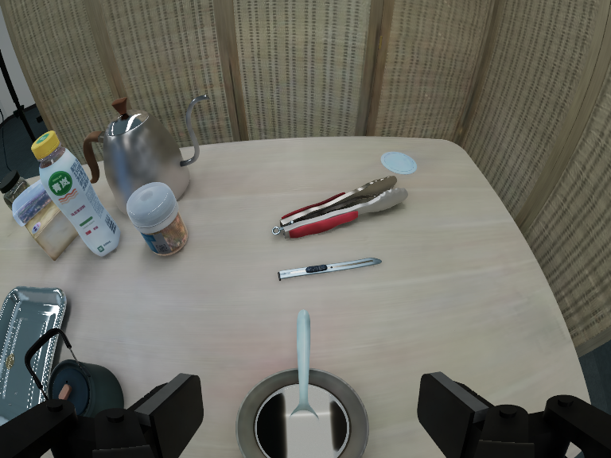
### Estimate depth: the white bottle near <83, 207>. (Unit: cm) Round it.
31

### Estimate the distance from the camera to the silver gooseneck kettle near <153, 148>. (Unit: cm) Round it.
38

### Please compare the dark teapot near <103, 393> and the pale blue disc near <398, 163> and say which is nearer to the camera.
dark teapot

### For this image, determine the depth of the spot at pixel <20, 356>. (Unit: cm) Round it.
24

